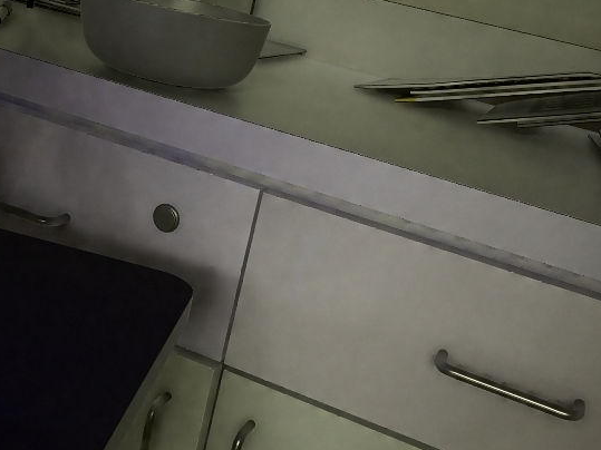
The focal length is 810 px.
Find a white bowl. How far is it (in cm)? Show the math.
Position in the image: (180, 35)
Endpoints: (81, 22), (258, 57)
Size in the image = sqrt((258 - 81)**2 + (57 - 22)**2) = 180 px
Real size ~ 15.2 cm
Depth = focal length * real size / size in the image = 810 * 15.2 / 180 = 68.4 cm
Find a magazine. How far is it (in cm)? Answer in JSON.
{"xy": [545, 111], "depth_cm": 89.1}
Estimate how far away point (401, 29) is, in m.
1.133
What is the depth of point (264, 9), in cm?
120.0
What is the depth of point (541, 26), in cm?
108.2
